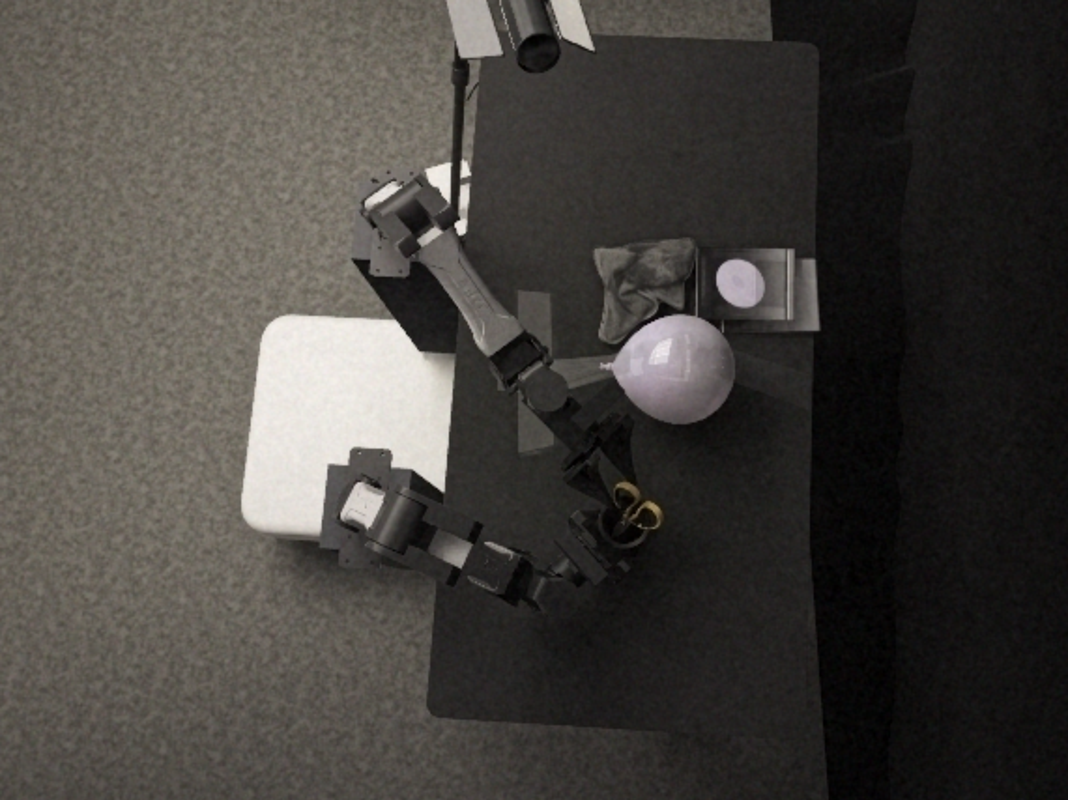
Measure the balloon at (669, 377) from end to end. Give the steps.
Actual size ≈ 17.2 cm
Opposite edges: (639, 408), (718, 329)
Size in pixels = √((718 − 639)² + (408 − 329)²) = 112 px
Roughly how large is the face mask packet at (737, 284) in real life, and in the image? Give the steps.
Actual size ≈ 15.4 cm
Opposite edges: (695, 284), (787, 284)
Size in pixels = 787 − 695 = 92 px
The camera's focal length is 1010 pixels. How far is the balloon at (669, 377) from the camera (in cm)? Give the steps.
Depth = focal length × actual size / size in pixels = 1010 × 17.2 / 112 = 155.1 cm
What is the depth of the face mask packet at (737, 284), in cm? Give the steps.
Depth = focal length × actual size / size in pixels = 1010 × 15.4 / 92 = 169.1 cm
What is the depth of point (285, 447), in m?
2.29
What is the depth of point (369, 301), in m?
2.59
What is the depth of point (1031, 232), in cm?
162.5
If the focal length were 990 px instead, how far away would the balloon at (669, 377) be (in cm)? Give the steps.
Depth = focal length × actual size / size in pixels = 990 × 17.2 / 112 = 152.0 cm
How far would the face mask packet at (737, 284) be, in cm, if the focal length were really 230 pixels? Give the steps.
Depth = focal length × actual size / size in pixels = 230 × 15.4 / 92 = 38.5 cm
